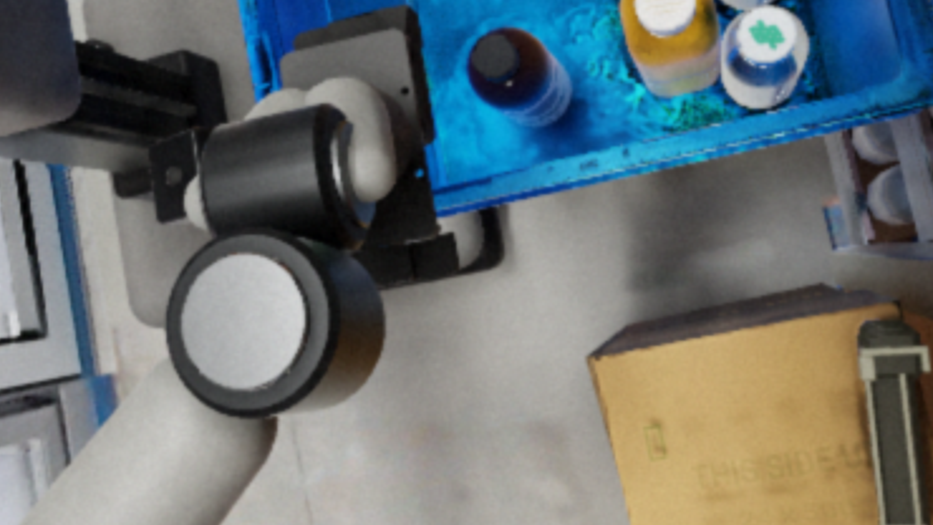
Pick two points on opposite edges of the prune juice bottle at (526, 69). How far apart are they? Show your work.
Physical span ~ 6.0 cm
Opposite edges: (491, 105), (547, 50)
Span in pixels = sqrt((547 - 491)**2 + (105 - 50)**2) = 78 px
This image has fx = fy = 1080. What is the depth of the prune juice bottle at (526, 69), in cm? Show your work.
Distance from the camera = focal length * physical span / span in pixels = 1080 * 6.0 / 78 = 83.1 cm
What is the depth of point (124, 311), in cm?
158.4
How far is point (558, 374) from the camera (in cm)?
139.7
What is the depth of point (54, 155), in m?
1.107
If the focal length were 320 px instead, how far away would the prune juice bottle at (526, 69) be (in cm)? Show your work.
Distance from the camera = focal length * physical span / span in pixels = 320 * 6.0 / 78 = 24.6 cm
